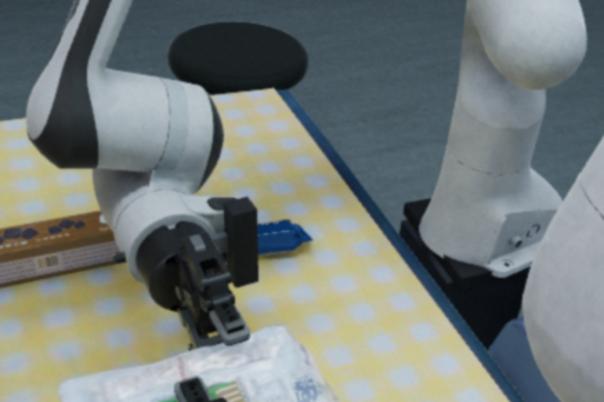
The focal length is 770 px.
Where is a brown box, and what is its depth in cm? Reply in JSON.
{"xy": [55, 246], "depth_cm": 91.7}
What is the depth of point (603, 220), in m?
0.253
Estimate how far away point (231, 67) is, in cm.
199.7
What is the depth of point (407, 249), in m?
1.063
